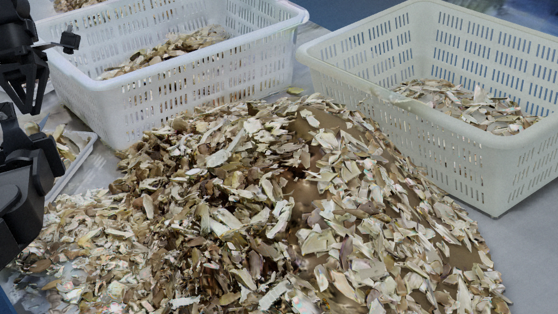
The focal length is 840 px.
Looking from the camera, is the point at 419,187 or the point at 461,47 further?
the point at 461,47

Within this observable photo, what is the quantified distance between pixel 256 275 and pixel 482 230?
1.530 ft

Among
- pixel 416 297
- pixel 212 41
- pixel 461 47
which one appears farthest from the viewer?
pixel 212 41

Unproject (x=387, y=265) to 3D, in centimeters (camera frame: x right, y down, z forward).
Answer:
(15.2, 15.2, 117.9)

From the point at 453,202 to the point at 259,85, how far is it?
0.573 metres

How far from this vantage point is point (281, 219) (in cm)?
118.7

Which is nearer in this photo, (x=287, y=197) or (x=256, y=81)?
(x=287, y=197)

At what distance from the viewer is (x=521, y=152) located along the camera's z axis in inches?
54.50

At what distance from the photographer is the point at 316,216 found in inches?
47.24

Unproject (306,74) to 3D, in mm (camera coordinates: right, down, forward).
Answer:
(65, -195, 1990)

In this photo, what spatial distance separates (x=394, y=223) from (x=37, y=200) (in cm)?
52.1

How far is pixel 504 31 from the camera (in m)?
1.705

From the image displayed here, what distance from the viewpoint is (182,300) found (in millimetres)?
1236

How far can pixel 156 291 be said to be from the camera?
130.4cm

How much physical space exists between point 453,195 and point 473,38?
42.0 centimetres

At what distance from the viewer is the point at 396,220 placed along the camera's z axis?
1.258 m

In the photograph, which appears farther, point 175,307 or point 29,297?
point 29,297

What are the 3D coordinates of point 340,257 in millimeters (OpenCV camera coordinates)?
(85, 138, 1157)

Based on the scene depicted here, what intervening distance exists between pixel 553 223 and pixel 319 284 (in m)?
0.524

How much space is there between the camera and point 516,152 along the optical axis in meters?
1.372

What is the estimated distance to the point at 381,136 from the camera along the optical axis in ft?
4.650

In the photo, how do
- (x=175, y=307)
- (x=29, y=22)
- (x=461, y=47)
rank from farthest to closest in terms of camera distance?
(x=461, y=47), (x=29, y=22), (x=175, y=307)

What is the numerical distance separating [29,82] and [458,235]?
739 mm
